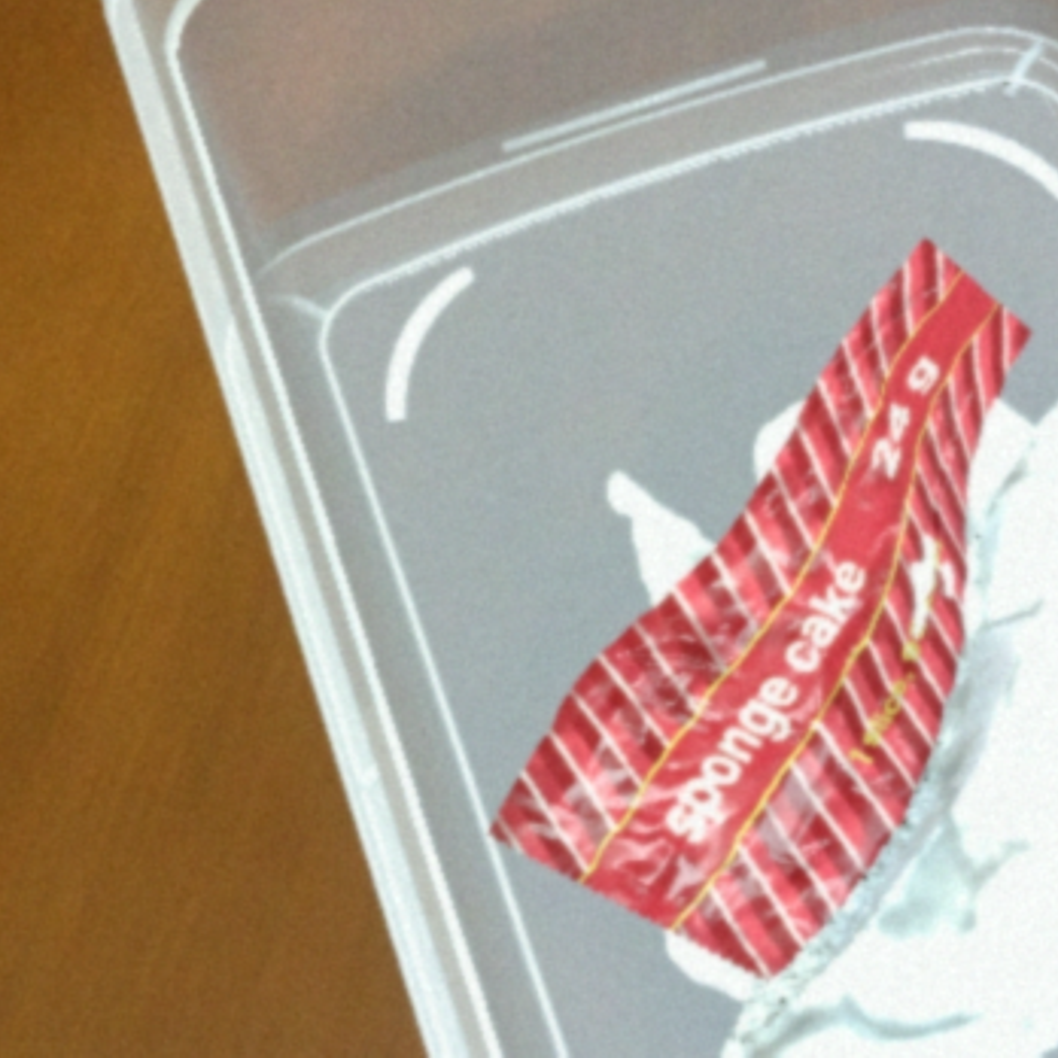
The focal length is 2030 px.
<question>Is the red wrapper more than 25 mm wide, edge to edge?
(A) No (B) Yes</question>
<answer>B</answer>
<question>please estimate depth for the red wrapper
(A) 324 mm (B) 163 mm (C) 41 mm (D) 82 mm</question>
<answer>A</answer>
